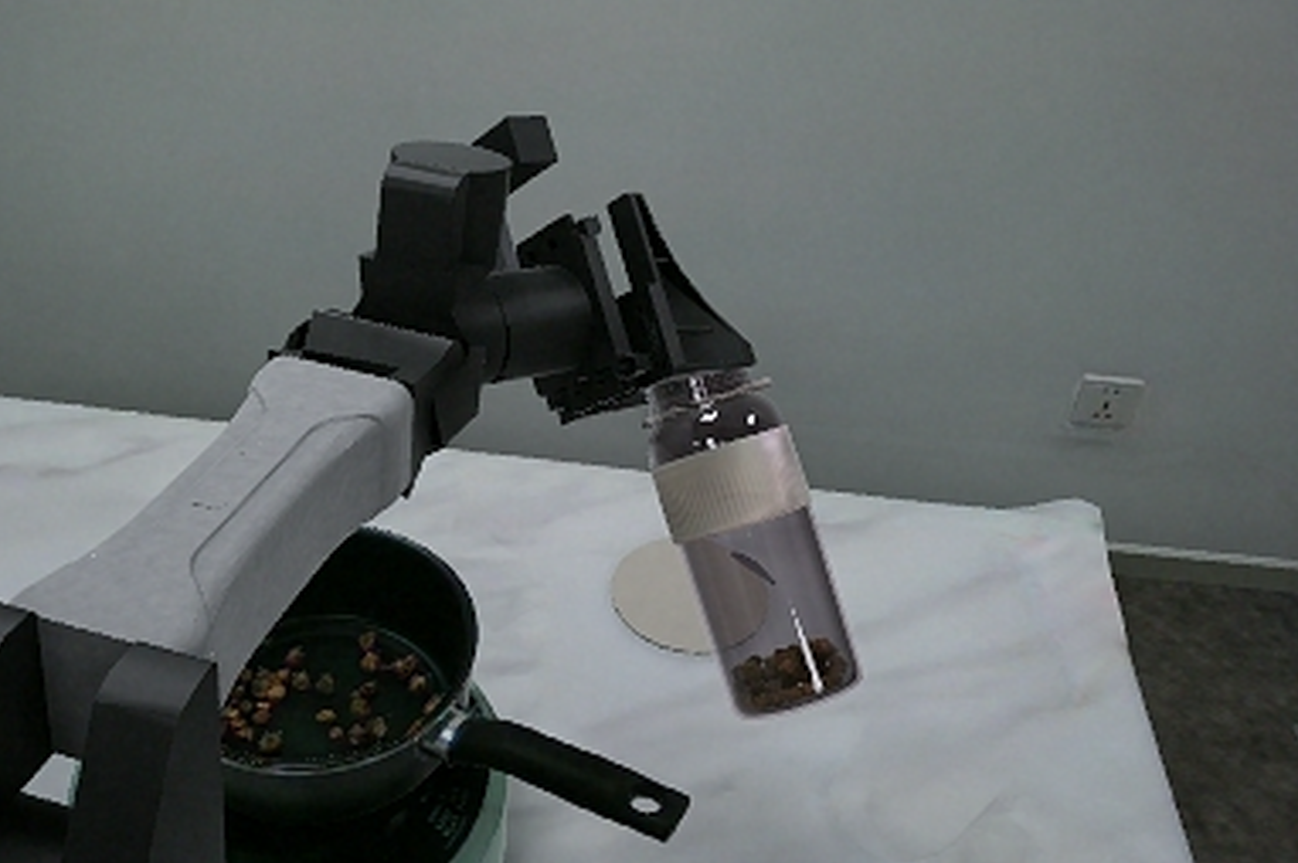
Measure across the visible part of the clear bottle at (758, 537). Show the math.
True size ≈ 7.7 cm
Opposite edges: (683, 563), (815, 519)
Size in pixels = sqrt((815 - 683)^2 + (563 - 519)^2) = 139 px
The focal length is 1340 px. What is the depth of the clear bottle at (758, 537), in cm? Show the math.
Depth = focal length * true size / size in pixels = 1340 * 7.7 / 139 = 74.2 cm
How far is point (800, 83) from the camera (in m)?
1.746
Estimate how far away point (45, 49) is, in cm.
178.7
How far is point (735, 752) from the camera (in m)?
0.949
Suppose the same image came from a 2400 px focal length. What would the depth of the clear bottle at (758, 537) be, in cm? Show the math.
Depth = focal length * true size / size in pixels = 2400 * 7.7 / 139 = 132.9 cm
